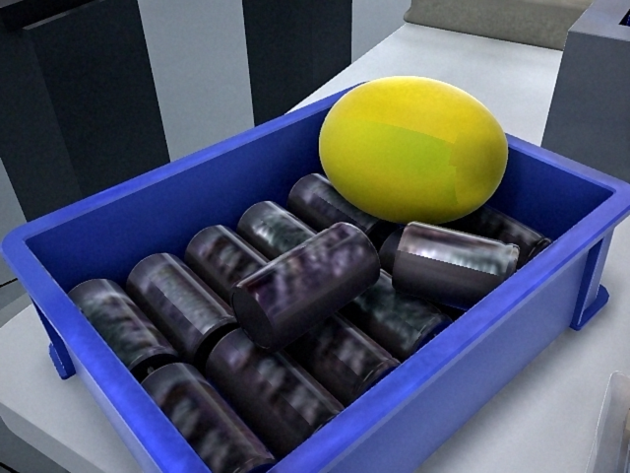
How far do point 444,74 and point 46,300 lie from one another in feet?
1.15

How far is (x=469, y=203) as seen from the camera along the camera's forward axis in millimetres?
235

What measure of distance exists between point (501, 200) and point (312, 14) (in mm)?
784

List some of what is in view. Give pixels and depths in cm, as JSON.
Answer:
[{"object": "yellow lemon", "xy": [413, 168], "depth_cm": 22.7}, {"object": "capacitor", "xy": [476, 263], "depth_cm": 20.6}]

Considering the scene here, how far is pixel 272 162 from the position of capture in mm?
287

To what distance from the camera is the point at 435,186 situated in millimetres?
228

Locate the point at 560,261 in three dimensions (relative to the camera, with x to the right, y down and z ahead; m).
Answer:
(0.082, 0.008, 0.201)

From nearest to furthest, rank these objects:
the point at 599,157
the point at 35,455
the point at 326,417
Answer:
the point at 326,417 < the point at 599,157 < the point at 35,455

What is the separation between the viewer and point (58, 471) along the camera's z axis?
1.03m

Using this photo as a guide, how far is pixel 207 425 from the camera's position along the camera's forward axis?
0.19 m

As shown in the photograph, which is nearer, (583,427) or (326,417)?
(326,417)

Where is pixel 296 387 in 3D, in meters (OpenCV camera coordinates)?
(-0.006, 0.049, 0.196)

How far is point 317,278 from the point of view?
0.661 feet

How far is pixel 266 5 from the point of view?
3.318 ft

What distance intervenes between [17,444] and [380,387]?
111.9cm

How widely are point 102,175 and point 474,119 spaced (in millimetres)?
561

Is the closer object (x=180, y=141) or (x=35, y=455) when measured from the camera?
(x=35, y=455)

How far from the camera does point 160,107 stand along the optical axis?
2102 millimetres
